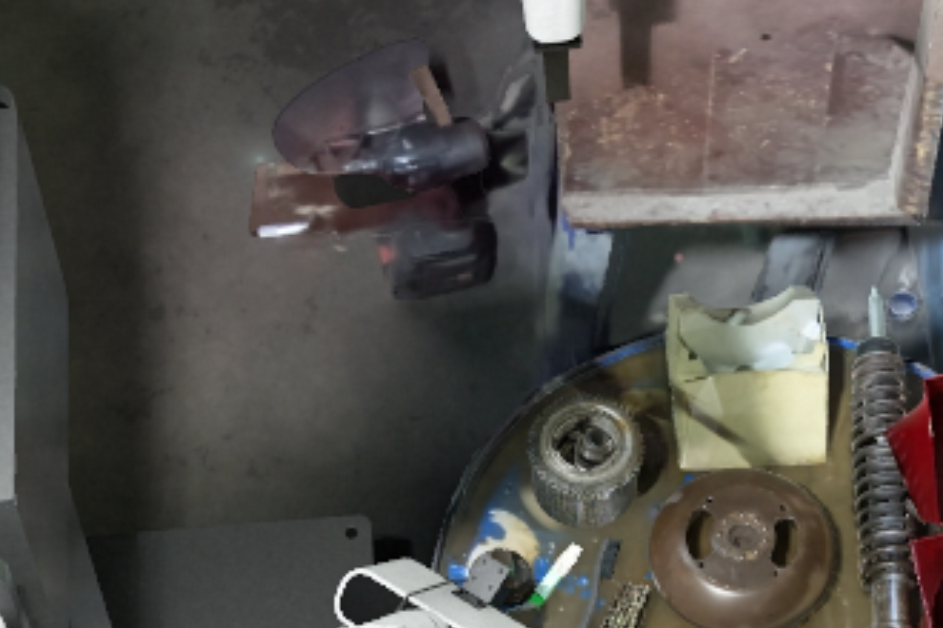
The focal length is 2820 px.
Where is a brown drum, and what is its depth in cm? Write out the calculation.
Pixel: (701, 598)
Edge pixels: (648, 552), (834, 552)
Apparent size = 834 - 648 = 186 px
Actual size ~ 16.0 cm
Depth = focal length * actual size / apparent size = 2820 * 16.0 / 186 = 242.6 cm
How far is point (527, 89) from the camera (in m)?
3.221
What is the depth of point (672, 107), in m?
2.548
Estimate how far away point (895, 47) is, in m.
2.500
